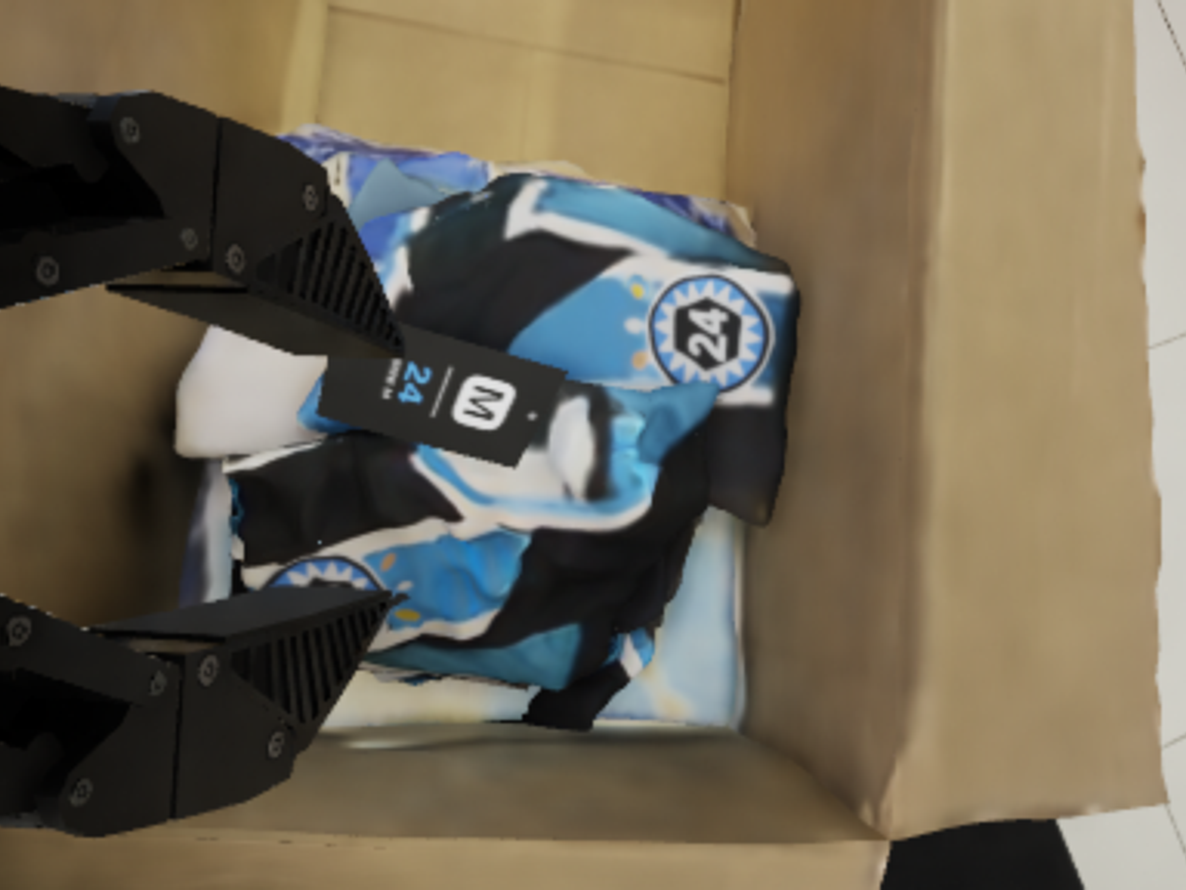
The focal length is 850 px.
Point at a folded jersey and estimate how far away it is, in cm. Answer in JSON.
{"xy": [511, 539], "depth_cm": 40.1}
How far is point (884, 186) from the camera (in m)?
0.355
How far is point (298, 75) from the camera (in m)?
0.556
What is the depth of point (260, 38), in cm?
51.2
